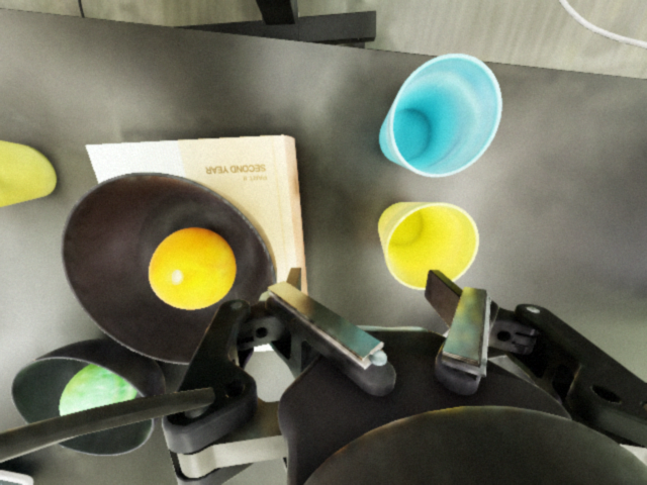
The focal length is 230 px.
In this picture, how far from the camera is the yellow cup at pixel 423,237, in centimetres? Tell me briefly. The camera is 26.6 centimetres from the yellow cup at pixel 423,237.
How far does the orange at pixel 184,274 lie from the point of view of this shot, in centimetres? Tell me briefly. 18.6 centimetres or so.
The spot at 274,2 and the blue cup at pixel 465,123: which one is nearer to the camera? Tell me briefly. The blue cup at pixel 465,123 is in front.
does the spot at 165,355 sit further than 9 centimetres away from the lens Yep.
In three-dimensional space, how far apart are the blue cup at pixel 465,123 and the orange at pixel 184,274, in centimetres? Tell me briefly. Roughly 26.4 centimetres.
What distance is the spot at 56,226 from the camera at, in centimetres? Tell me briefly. I'd estimate 27.6 centimetres.
